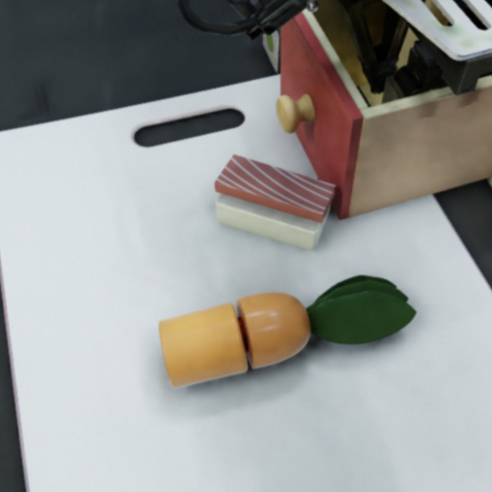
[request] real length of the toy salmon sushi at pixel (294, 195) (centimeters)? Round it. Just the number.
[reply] 7
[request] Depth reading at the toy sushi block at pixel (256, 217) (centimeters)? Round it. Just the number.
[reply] 38
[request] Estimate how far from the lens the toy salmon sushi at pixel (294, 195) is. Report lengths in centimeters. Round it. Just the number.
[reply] 38
